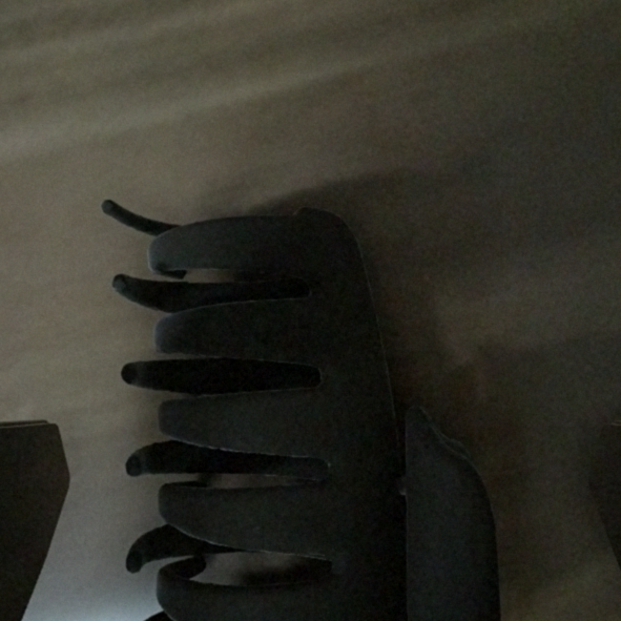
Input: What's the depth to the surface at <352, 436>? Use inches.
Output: 4.3 inches.
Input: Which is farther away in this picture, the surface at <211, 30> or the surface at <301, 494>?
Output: The surface at <211, 30>.
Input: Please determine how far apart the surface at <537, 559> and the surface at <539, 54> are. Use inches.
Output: 3.5 inches.
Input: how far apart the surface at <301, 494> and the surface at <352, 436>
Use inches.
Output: 0.4 inches.
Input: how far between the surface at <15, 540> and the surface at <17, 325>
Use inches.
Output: 2.0 inches.
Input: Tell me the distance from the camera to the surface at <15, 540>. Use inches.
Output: 3.8 inches.
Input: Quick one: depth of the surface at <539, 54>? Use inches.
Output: 5.7 inches.
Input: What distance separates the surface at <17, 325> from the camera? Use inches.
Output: 5.5 inches.
